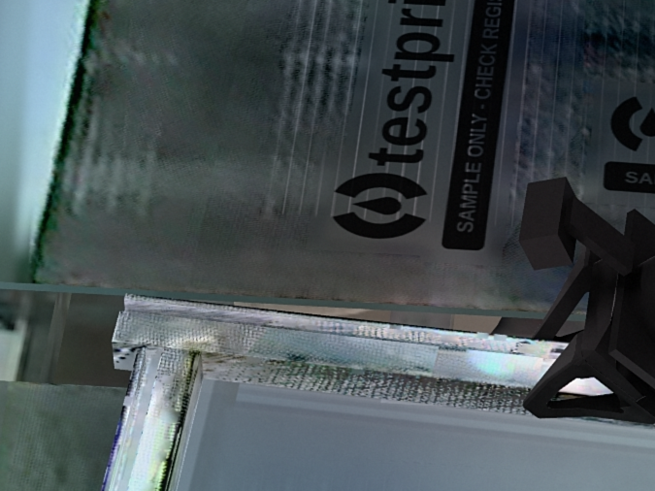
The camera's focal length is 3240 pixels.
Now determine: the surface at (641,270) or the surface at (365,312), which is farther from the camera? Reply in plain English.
the surface at (365,312)
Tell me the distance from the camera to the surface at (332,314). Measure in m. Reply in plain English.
Its depth is about 2.84 m.
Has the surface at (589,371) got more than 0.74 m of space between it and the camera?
Yes
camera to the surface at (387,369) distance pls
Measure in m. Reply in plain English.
Roughly 1.81 m from the viewpoint.
